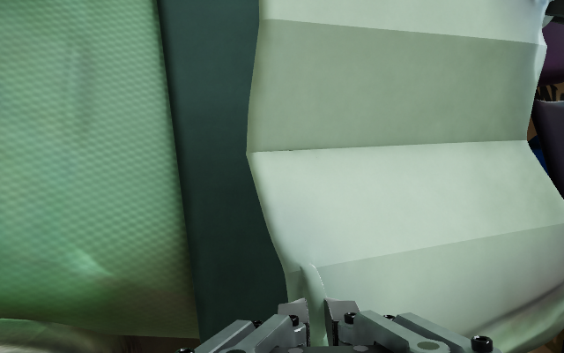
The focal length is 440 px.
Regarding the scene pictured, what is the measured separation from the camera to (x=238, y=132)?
379mm

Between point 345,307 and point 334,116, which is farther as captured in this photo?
point 334,116

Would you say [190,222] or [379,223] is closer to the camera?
[379,223]

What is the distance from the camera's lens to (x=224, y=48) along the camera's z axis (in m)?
0.386

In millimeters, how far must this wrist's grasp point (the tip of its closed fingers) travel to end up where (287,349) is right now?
95

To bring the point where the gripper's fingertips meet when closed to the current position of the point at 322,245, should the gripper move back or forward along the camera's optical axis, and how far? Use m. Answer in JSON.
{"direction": "forward", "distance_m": 0.021}

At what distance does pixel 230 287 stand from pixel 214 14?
0.233 m

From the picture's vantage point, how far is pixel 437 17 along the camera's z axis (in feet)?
1.056

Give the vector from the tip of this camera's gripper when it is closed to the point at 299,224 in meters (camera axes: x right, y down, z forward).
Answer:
(-0.007, -0.038, 0.025)

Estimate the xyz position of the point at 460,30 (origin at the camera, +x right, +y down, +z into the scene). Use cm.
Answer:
(13.3, -10.9, 33.1)

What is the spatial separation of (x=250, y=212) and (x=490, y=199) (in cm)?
19.1

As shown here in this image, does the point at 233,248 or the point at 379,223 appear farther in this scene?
the point at 233,248

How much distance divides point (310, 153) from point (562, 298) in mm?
239

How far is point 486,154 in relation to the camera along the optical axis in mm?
372

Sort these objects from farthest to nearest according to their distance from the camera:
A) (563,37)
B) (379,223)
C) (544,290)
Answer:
(563,37) > (544,290) > (379,223)

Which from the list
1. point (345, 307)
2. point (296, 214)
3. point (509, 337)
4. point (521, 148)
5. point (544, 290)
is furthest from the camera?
point (521, 148)

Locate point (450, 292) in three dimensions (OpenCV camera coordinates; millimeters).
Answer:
(111, 76, 292)

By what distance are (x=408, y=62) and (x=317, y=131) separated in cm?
8.7

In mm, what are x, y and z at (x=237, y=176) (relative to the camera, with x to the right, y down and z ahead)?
(-37, 0, 373)

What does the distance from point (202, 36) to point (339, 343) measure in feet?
0.973

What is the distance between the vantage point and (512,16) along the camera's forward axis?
0.358m

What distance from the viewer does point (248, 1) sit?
0.402 m

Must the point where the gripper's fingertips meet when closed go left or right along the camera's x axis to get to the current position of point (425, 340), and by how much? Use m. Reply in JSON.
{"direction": "right", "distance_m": 0.023}

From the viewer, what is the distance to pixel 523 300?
327 mm

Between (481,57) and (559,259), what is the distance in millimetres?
174

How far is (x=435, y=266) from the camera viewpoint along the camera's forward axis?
0.289m

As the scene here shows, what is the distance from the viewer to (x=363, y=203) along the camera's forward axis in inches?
11.28
